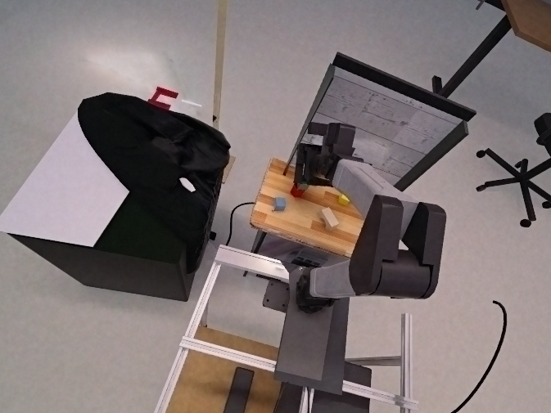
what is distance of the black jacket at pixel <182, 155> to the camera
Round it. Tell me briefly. Roughly 0.81 m from the viewpoint.
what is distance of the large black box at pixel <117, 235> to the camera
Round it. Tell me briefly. Roughly 0.72 m from the viewpoint.
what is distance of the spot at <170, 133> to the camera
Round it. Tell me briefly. Roughly 0.84 m from the viewpoint.
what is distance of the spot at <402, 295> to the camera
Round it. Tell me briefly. Roughly 0.33 m from the viewpoint.
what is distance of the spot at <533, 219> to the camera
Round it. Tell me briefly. Roughly 1.73 m from the viewpoint.
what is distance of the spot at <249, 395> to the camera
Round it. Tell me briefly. Roughly 0.87 m from the viewpoint.
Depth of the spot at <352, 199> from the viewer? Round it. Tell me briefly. I'd estimate 0.44 m.
